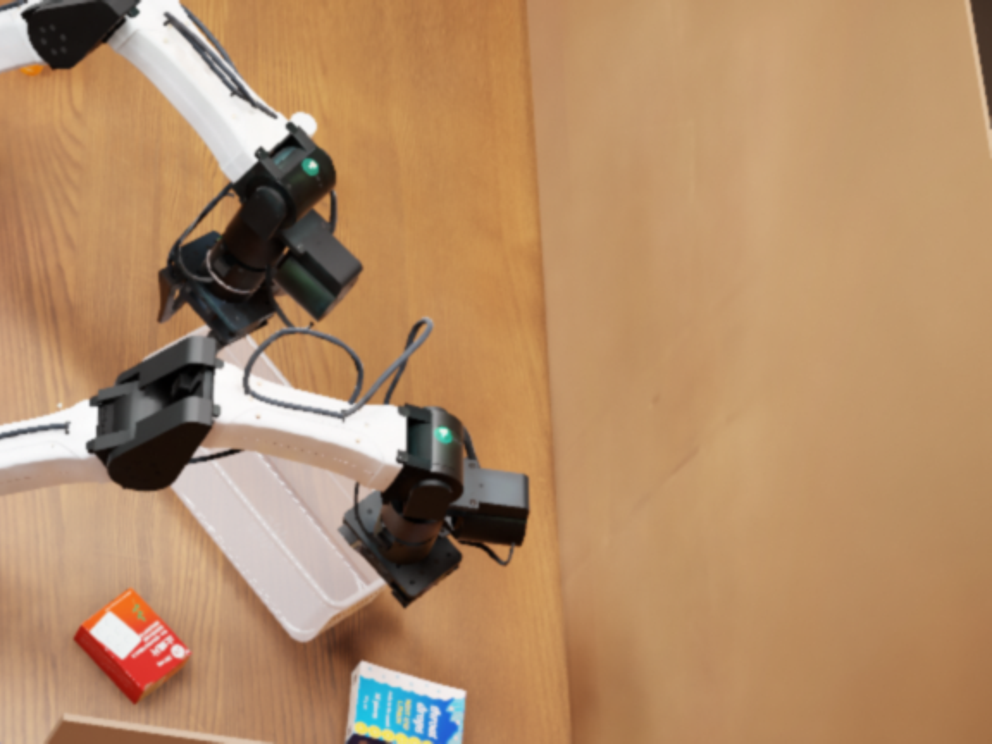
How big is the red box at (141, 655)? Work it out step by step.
Actual size ≈ 9.1 cm
Opposite edges: (99, 610), (165, 680)
Size in pixels = sqrt((165 - 99)^2 + (680 - 610)^2) = 96 px
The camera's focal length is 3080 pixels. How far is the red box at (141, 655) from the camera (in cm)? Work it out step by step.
Distance from the camera = focal length * actual size / size in pixels = 3080 * 9.1 / 96 = 292.0 cm
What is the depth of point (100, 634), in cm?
289.3
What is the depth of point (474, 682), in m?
3.06
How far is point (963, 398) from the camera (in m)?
2.53
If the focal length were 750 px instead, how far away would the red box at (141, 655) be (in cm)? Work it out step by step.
Distance from the camera = focal length * actual size / size in pixels = 750 * 9.1 / 96 = 71.1 cm
